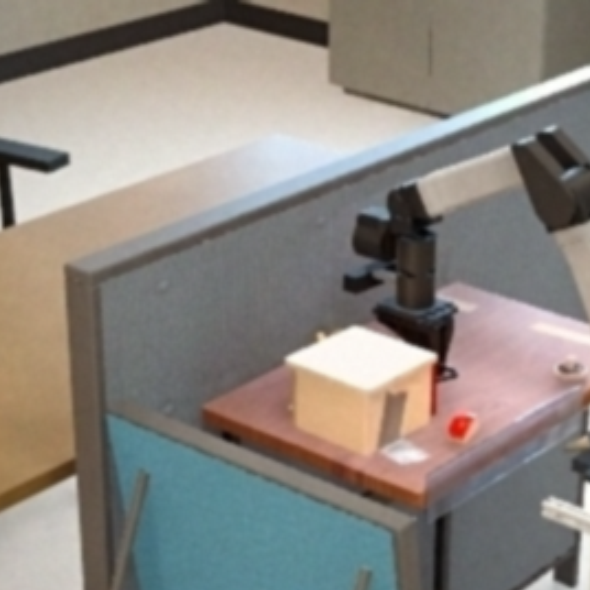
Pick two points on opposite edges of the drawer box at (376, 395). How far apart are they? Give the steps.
True span ≈ 20.3 cm
Edges: (293, 368), (429, 413)
Span in the image = √((429 - 293)² + (413 - 368)²) = 143 px
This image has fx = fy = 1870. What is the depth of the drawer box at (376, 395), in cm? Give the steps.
Depth = focal length · true span / span in the image = 1870 · 20.3 / 143 = 265.5 cm
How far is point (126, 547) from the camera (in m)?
2.487
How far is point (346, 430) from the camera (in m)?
2.516
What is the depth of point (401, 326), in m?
2.672
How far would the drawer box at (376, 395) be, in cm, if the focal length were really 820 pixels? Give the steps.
Depth = focal length · true span / span in the image = 820 · 20.3 / 143 = 116.4 cm
